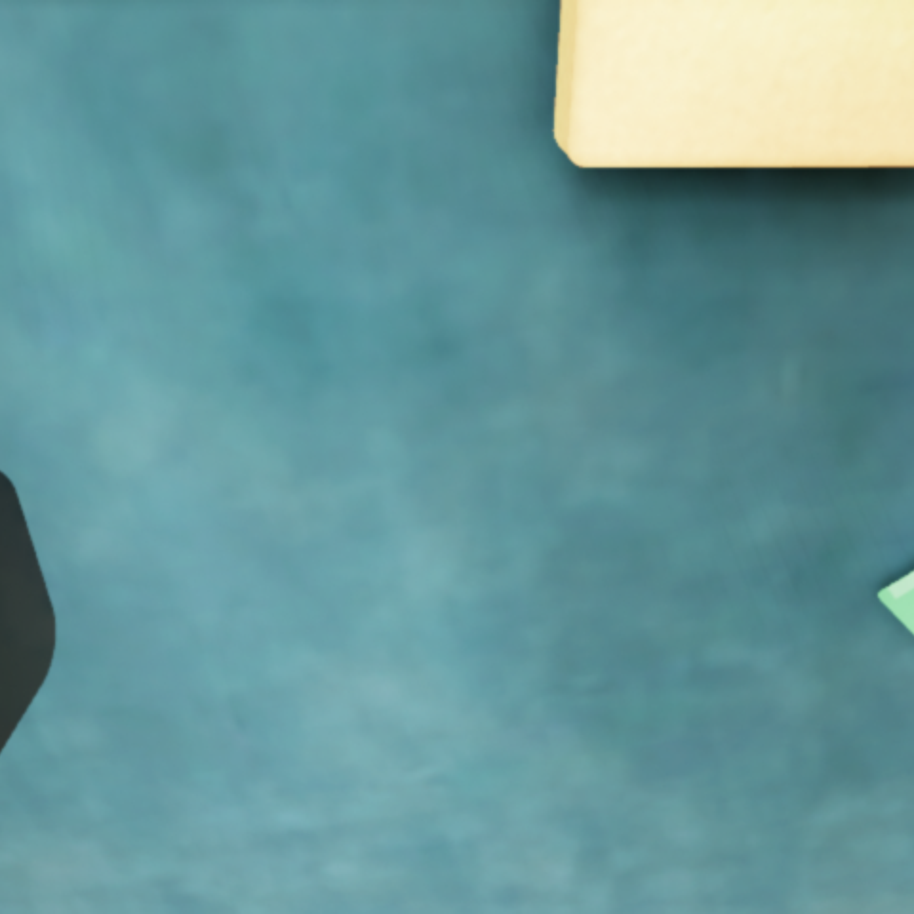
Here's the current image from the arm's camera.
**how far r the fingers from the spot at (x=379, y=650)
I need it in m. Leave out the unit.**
0.101

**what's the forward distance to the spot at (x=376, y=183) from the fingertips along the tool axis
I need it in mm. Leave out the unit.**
64

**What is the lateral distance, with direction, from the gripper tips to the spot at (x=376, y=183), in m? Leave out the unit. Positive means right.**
-0.017

